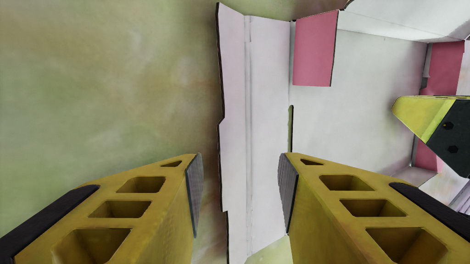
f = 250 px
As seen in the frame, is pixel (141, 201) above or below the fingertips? below
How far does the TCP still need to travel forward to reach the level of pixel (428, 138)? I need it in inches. 2.9 inches
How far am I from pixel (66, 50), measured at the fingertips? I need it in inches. 2.7 inches
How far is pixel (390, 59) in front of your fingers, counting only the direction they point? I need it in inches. 5.0 inches
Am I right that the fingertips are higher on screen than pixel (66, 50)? no
